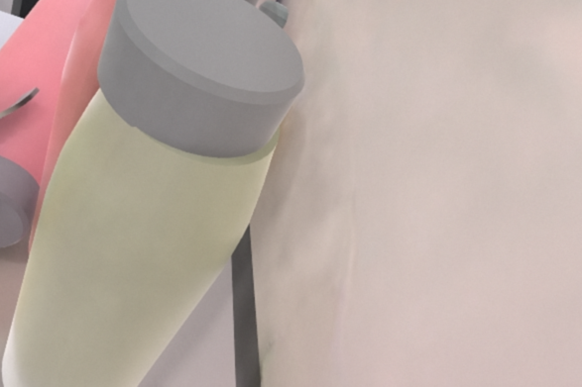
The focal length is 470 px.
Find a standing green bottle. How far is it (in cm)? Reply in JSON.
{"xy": [141, 235], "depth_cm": 11.7}
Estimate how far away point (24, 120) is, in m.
0.236
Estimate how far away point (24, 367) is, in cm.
17.5
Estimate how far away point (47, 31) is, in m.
0.288
